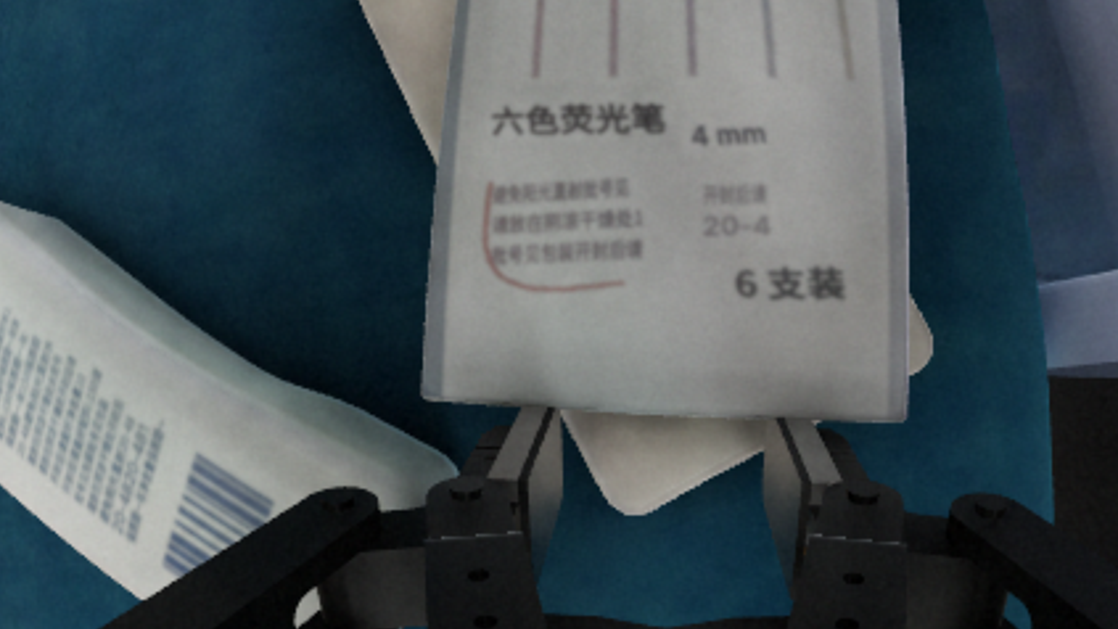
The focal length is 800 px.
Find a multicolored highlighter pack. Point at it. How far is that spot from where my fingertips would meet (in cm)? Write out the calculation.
Where the fingertips would meet: at (663, 460), depth ≈ 15.2 cm
Multicolored highlighter pack: at (588, 96), depth ≈ 15.7 cm
Forward = object depth - fingertip depth = 15.7 - 15.2 = 0.5 cm
Right of the fingertips ≈ -1.5 cm
Down from the fingertips ≈ -7.2 cm
Straight-line distance = sqrt(forward^2 + right^2 + down^2) = sqrt(0.5^2 + (-1.5)^2 + (-7.2)^2) = 7.4 cm
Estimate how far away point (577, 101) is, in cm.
15.7
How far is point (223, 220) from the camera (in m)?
0.198
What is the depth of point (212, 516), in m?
0.147
